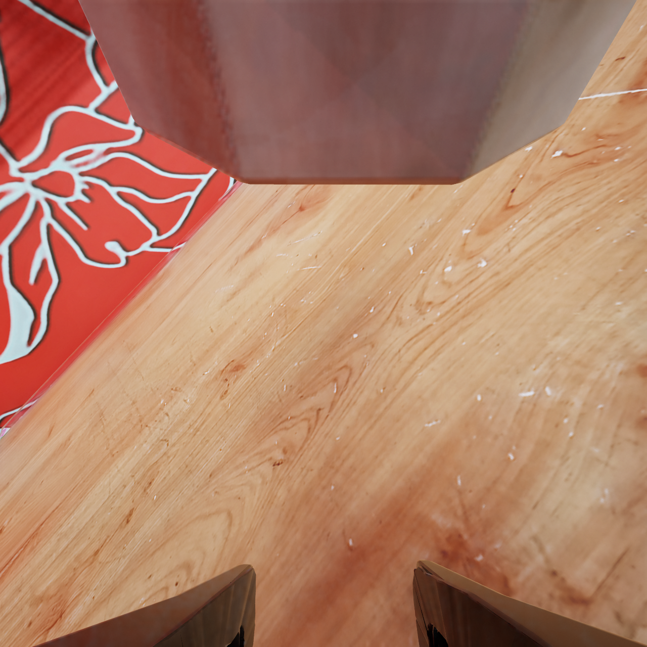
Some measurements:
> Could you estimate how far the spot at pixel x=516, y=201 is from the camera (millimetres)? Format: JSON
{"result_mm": 202}
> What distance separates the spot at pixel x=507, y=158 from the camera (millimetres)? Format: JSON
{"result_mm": 223}
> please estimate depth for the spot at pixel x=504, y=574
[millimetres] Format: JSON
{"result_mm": 122}
